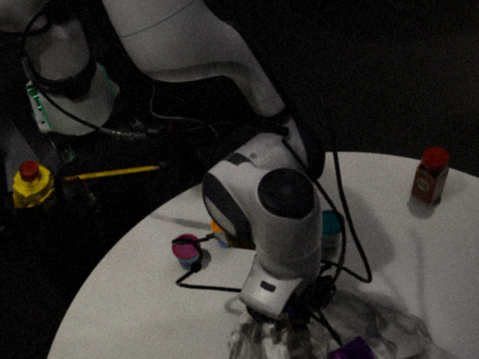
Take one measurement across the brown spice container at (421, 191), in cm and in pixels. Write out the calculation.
True span ≈ 5.7 cm
Edges: (414, 178), (444, 186)
Apparent span = √((444 − 414)² + (186 − 178)²) = 31 px
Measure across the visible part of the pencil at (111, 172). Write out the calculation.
True span ≈ 19.4 cm
Edges: (63, 179), (160, 166)
Apparent span = √((160 − 63)² + (179 − 166)²) = 98 px
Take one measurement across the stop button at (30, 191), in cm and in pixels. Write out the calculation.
True span ≈ 8.1 cm
Edges: (12, 194), (54, 188)
Apparent span = √((54 − 12)² + (194 − 188)²) = 42 px
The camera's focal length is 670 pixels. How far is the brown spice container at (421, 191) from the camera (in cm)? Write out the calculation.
Distance from the camera = focal length × true span ÷ apparent span = 670 × 5.7 ÷ 31 = 123.2 cm
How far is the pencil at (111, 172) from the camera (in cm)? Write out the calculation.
Distance from the camera = focal length × true span ÷ apparent span = 670 × 19.4 ÷ 98 = 132.6 cm
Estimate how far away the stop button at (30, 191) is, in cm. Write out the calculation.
Distance from the camera = focal length × true span ÷ apparent span = 670 × 8.1 ÷ 42 = 129.2 cm
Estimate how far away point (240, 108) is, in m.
1.400
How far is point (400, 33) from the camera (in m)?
2.541
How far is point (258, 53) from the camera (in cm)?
85.3
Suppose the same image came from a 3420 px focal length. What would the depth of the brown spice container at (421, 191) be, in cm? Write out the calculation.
Distance from the camera = focal length × true span ÷ apparent span = 3420 × 5.7 ÷ 31 = 628.8 cm
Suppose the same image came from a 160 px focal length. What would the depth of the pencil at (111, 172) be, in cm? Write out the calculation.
Distance from the camera = focal length × true span ÷ apparent span = 160 × 19.4 ÷ 98 = 31.7 cm
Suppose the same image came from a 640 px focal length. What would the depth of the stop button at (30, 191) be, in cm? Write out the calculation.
Distance from the camera = focal length × true span ÷ apparent span = 640 × 8.1 ÷ 42 = 123.4 cm
